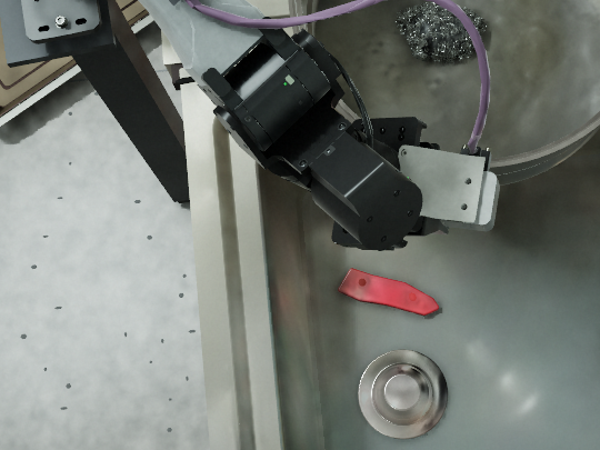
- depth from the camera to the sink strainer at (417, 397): 5 feet
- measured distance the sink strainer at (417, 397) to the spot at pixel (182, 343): 3 feet
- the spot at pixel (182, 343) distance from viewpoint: 8 feet
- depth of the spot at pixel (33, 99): 8 feet
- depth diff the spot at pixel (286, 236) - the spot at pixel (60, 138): -3 feet
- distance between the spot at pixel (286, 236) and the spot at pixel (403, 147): 1 foot
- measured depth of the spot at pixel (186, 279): 8 feet
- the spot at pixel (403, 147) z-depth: 4 feet
